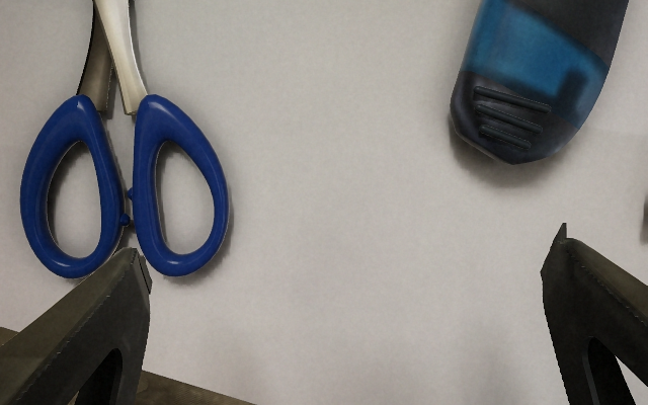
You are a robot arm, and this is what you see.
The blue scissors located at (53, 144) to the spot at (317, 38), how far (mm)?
roughly 90 millimetres
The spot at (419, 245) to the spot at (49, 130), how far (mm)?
roughly 125 millimetres
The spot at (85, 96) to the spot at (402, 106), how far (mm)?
roughly 101 millimetres
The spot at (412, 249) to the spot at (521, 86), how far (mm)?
roughly 63 millimetres
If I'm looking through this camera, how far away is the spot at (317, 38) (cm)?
The depth is 16.3 centimetres.
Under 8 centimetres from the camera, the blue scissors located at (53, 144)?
Nope
